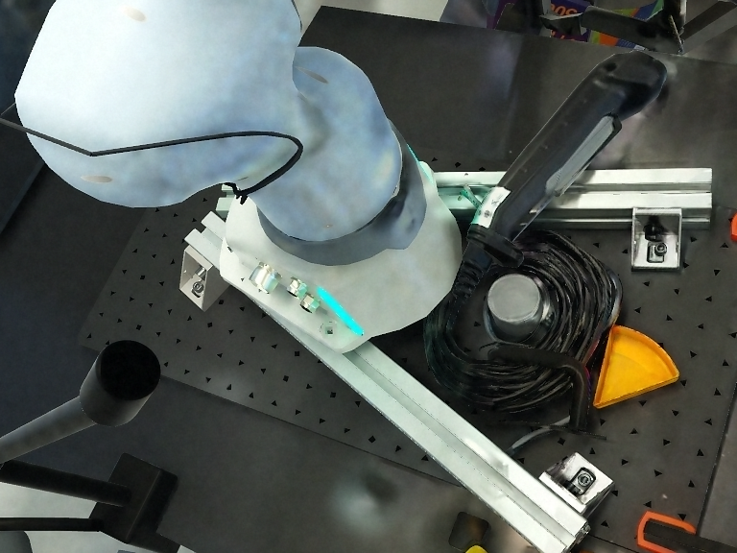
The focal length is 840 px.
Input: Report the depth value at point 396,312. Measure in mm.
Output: 683 millimetres
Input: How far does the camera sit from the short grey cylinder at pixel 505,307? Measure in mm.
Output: 678 millimetres
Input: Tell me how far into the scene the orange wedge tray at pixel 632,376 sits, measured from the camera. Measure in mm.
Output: 680 millimetres
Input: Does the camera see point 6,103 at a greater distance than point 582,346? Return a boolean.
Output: true
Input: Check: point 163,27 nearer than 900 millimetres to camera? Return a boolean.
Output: true
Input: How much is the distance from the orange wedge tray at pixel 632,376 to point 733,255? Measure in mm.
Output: 137 millimetres
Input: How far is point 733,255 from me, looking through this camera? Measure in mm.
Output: 706 millimetres
